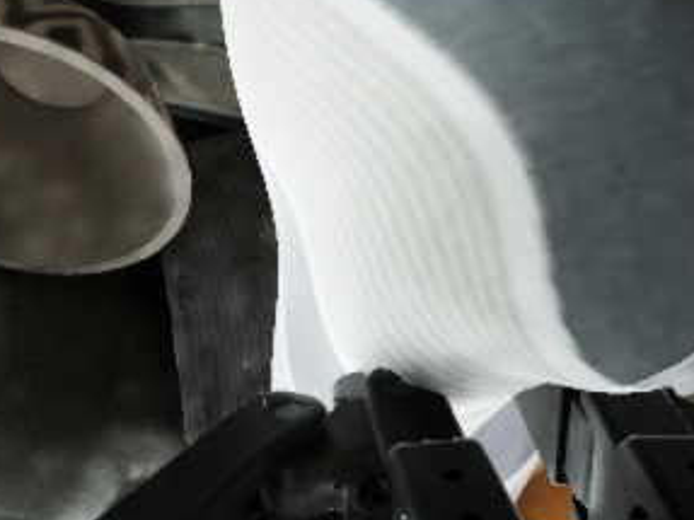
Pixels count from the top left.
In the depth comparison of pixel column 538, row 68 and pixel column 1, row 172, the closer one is pixel column 538, row 68.
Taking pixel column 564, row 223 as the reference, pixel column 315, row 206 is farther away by 6.5 centimeters.
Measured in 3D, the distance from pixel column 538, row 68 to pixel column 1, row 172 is 84.6 centimeters.
